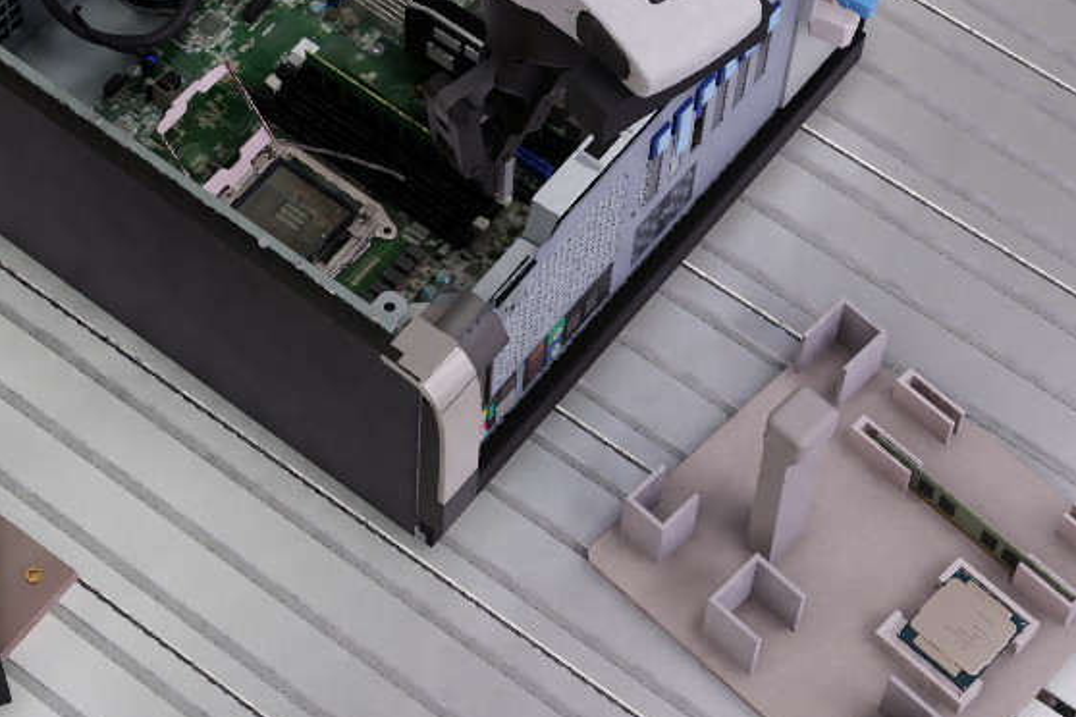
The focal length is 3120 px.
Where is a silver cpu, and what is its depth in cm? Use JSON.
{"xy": [978, 623], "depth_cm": 162.3}
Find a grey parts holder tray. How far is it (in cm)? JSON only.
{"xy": [833, 579], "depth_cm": 165.5}
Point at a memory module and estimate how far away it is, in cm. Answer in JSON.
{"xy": [346, 87], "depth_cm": 178.6}
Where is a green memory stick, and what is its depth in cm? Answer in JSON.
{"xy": [970, 527], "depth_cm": 166.0}
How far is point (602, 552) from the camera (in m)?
1.663
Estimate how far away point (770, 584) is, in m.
1.622
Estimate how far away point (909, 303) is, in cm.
176.6
